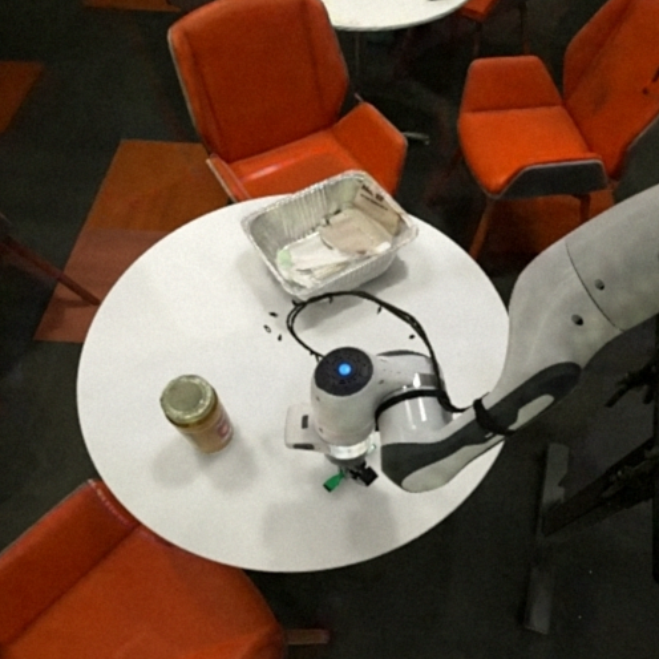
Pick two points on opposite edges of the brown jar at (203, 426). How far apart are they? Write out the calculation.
Real size ≈ 8.6 cm
Edge pixels: (183, 438), (228, 413)
Size in the image = √((228 - 183)² + (438 - 413)²) = 51 px
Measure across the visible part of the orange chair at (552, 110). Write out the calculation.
Real size ≈ 65.1 cm
Edge pixels: (491, 58), (626, 174)
Size in the image = √((626 - 491)² + (174 - 58)²) = 178 px
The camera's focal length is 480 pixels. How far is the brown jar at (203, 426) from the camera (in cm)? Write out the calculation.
Depth = focal length × real size / size in the image = 480 × 8.6 / 51 = 80.9 cm
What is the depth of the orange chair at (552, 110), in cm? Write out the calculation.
Depth = focal length × real size / size in the image = 480 × 65.1 / 178 = 175.6 cm
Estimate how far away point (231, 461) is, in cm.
89.5
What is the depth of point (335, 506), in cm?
86.3
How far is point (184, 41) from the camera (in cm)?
142.7
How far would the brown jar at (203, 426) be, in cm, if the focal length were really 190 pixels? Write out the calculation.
Depth = focal length × real size / size in the image = 190 × 8.6 / 51 = 32.0 cm
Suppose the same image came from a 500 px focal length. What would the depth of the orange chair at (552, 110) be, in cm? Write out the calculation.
Depth = focal length × real size / size in the image = 500 × 65.1 / 178 = 182.9 cm
